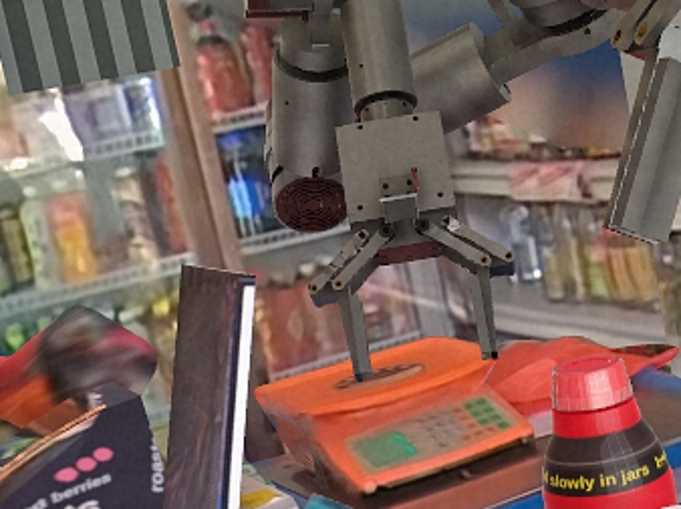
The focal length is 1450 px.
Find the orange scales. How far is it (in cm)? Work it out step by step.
Position in the image: (401, 413)
Endpoints: (292, 456), (491, 387)
Apparent size = √((491 - 292)² + (456 - 387)²) = 211 px
Real size ≈ 28.5 cm
Depth = focal length · real size / apparent size = 1450 · 28.5 / 211 = 195.9 cm
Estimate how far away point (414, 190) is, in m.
1.08
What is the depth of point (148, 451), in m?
1.44
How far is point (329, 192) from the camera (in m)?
1.33
